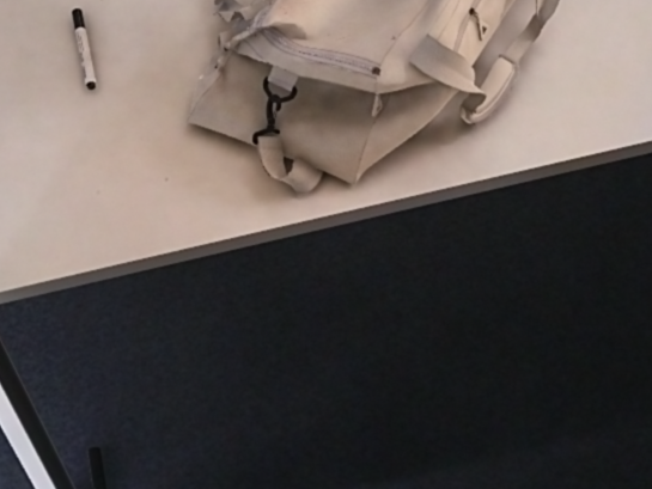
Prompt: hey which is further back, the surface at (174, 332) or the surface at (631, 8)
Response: the surface at (174, 332)

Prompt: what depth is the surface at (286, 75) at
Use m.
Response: ~1.69 meters

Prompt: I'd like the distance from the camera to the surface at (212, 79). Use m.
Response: ~1.76 meters

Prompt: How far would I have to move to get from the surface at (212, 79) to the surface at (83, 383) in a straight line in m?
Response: ~0.86 meters

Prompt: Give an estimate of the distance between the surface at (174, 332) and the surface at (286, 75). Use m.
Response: ~0.90 meters

